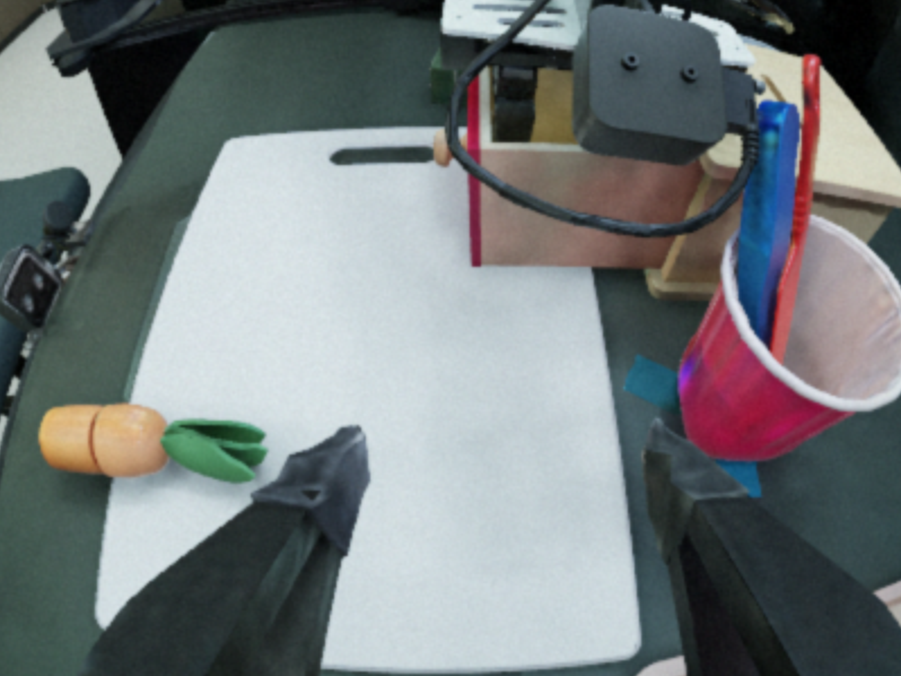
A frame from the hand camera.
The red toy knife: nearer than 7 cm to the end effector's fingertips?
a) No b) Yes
a) No
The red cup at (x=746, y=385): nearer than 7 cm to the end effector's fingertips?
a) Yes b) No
b) No
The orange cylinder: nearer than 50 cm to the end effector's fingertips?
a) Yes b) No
a) Yes
